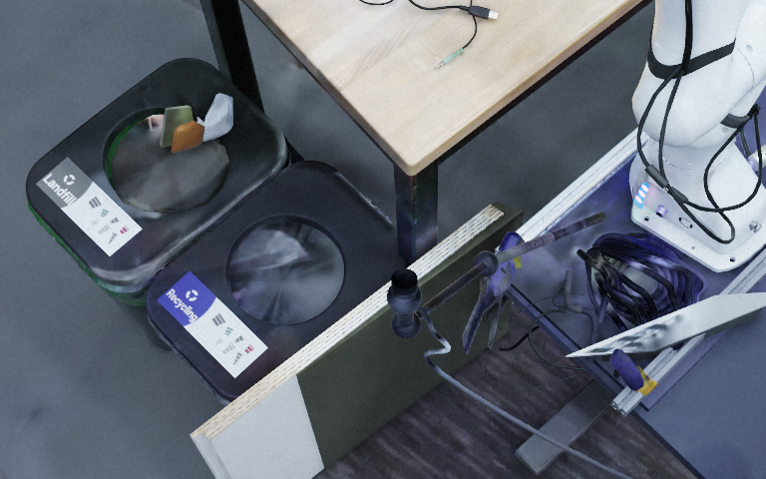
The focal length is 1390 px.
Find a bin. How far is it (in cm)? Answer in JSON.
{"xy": [174, 162], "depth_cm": 243.1}
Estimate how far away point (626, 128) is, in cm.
303.7
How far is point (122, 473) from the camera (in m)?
2.771
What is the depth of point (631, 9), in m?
2.133
